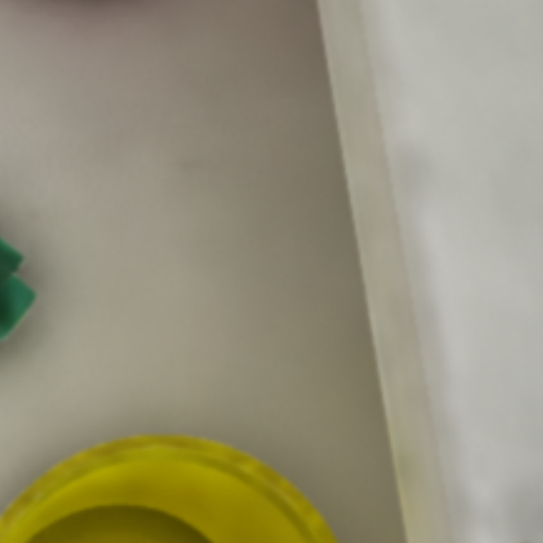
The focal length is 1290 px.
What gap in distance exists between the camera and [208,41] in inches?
9.80

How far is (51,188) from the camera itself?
0.228m

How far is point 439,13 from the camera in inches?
6.91

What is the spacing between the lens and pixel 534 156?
6.87 inches

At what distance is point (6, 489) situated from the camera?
0.688 ft

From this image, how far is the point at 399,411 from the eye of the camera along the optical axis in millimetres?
164

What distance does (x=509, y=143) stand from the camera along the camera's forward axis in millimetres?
174

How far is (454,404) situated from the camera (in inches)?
6.27

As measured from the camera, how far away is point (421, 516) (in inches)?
6.28
